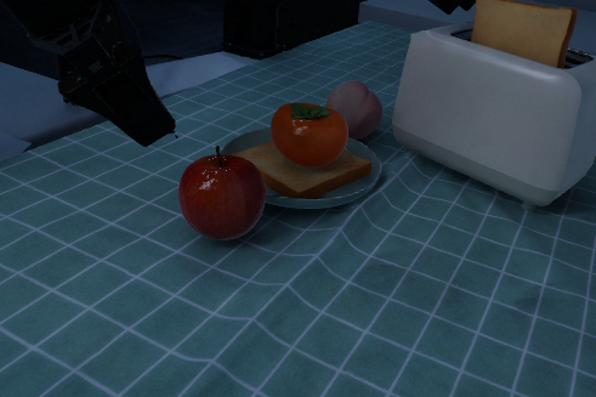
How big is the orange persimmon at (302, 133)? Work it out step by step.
Actual size: about 8.2 cm
Edge pixels: (270, 125), (345, 144)
Size in the image = sqrt((345 - 270)^2 + (144 - 125)^2) = 77 px
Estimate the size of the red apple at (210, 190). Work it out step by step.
Actual size: about 7.7 cm
Edge pixels: (182, 176), (260, 216)
Size in the image = sqrt((260 - 182)^2 + (216 - 176)^2) = 88 px
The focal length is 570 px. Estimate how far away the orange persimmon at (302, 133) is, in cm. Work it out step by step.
Distance = focal length * actual size / size in the image = 570 * 8.2 / 77 = 60.7 cm
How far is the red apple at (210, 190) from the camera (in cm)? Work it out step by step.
Distance = focal length * actual size / size in the image = 570 * 7.7 / 88 = 49.9 cm
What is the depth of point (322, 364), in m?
0.410
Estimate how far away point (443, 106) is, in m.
0.658
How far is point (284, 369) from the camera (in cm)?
39.8
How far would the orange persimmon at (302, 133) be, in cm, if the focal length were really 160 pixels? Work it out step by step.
Distance = focal length * actual size / size in the image = 160 * 8.2 / 77 = 17.0 cm
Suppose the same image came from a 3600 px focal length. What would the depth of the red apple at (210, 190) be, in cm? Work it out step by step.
Distance = focal length * actual size / size in the image = 3600 * 7.7 / 88 = 315.0 cm
